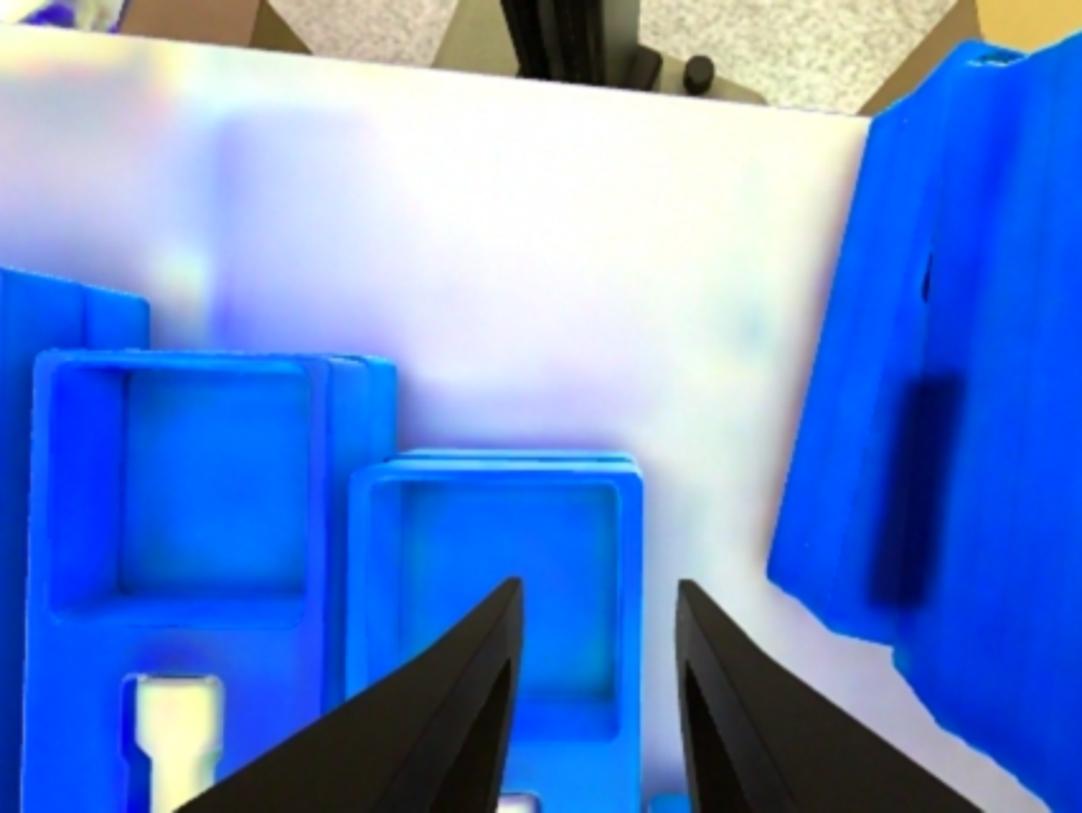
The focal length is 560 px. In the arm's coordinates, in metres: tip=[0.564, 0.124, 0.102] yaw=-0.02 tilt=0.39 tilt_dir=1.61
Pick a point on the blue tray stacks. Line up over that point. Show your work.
Blue tray stacks: pixel (867, 308)
Spot straight below the gripper: (607, 536)
Gap right in the image ≈ 0.076 m
Gap up in the image ≈ 0.071 m
Image right, in the arm's axes = (cos(yaw), sin(yaw)) = (cos(-0.02), sin(-0.02)) = (1.000, -0.020)
Image up, in the arm's axes = (-sin(yaw), cos(yaw)) = (0.020, 1.000)
Move = gap right × image right + gap up × image up = 0.076 × (1.000, -0.020) + 0.071 × (0.020, 1.000) = (0.077, 0.069) m
Goal = tip + move = (0.564, 0.124) + (0.077, 0.069) = (0.641, 0.193) m
Length of the move = √(0.077² + 0.069²) = 0.103 m
Lined up before moving (within 0.02 m)? 0.103 ≥ 0.02, so no
